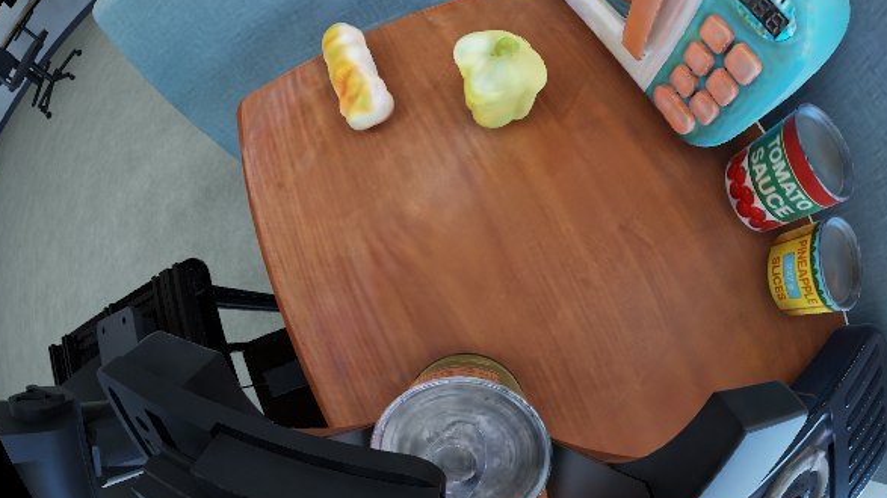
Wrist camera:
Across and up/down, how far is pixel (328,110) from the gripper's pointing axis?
left 4.2 inches / up 5.7 inches
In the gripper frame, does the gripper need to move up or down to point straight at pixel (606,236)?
up
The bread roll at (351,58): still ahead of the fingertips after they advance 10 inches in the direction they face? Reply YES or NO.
NO
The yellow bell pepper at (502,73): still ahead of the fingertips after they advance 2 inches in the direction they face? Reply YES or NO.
YES
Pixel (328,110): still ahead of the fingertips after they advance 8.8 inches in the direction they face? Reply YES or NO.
NO
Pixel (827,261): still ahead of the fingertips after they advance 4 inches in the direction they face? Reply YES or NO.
NO
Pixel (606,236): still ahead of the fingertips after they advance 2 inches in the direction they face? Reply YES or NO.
YES
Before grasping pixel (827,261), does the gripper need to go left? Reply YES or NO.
NO
